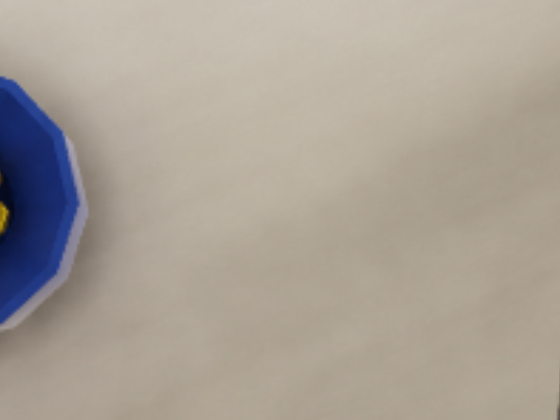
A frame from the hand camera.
Camera-to-surface at x=120, y=205 range?
29.4cm
Can you tell how far the surface at x=154, y=293 is from the camera?
29.2cm
What's the camera depth reading for the surface at x=191, y=7?
30.1cm
How far are the surface at x=191, y=7 and the surface at x=92, y=358 from each other?
8.4cm
Under 40cm from the camera, the surface at x=92, y=358? (yes/no)
Yes
i need the depth for the surface at x=473, y=322
29.2cm
From this vantage point, how far off is the surface at x=527, y=205?
29.6cm
Are the camera and the surface at x=243, y=4 more than 50cm apart? (yes/no)
No
